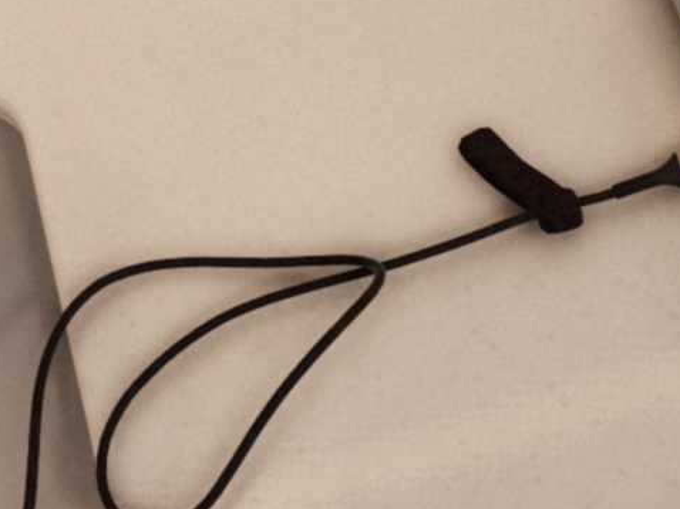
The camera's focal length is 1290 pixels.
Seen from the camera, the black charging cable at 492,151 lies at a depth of 425 mm.
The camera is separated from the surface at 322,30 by 443 mm.
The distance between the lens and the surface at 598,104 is 434 mm.
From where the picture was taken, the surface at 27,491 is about 365 mm away.
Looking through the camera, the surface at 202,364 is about 412 mm away.
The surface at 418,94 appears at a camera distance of 436 mm.
